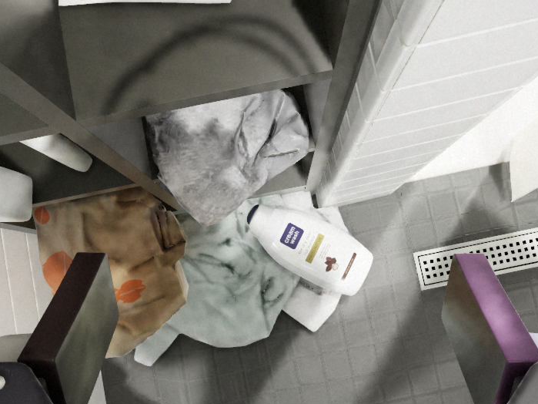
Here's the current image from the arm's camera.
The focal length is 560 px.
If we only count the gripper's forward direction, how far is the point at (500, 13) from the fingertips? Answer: 18.3 cm
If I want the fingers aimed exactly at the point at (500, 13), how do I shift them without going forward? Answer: Right by 11.6 cm, up by 2.7 cm
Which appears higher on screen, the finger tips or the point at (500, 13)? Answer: The point at (500, 13)
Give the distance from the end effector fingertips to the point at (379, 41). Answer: 25.1 cm
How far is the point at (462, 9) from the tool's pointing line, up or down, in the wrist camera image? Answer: Up by 3.2 cm
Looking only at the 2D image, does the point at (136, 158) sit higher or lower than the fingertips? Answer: Higher
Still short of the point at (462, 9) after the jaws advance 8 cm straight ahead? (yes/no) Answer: Yes
